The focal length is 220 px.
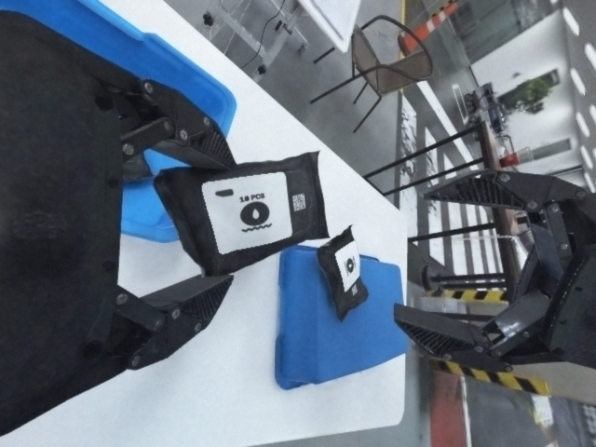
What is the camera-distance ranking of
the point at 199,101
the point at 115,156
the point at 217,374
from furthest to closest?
the point at 199,101
the point at 217,374
the point at 115,156

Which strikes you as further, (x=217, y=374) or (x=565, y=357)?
(x=217, y=374)

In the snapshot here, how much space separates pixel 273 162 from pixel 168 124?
0.299ft

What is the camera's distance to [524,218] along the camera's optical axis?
1.311 m

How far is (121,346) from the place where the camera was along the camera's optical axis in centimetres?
9.9

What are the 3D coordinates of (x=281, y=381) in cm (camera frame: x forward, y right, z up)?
(36.3, -2.3, -25.5)

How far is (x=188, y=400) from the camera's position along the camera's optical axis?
0.291 meters

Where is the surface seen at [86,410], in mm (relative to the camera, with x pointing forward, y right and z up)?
(242, -210, -188)

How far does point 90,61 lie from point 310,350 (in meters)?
0.362

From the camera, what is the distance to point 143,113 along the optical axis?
0.347 ft

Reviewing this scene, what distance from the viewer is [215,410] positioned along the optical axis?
305 mm

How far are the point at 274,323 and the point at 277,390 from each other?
0.101 metres

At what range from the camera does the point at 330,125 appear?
1910 millimetres

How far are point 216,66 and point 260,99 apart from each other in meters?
0.091

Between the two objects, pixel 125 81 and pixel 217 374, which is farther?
pixel 217 374

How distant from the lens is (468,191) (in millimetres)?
147

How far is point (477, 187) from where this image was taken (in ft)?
0.468
